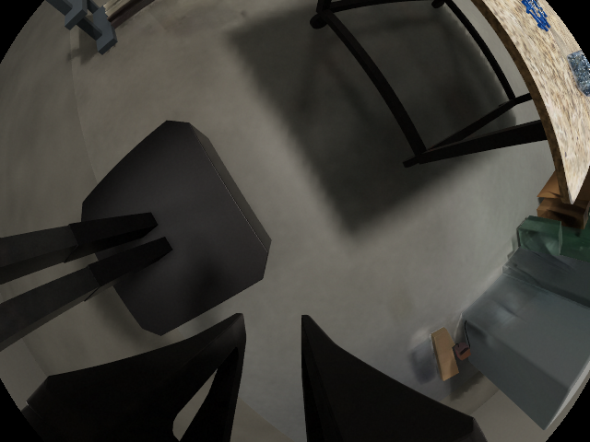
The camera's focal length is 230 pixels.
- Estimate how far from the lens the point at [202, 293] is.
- Roughly 68.4 cm.
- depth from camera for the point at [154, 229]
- I'd say 65.4 cm.
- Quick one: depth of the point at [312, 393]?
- Estimated at 6.1 cm.
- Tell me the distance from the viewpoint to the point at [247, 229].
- About 67.2 cm.
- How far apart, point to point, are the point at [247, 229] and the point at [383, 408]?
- Looks like 66.5 cm.
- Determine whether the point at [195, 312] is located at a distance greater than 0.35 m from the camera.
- yes
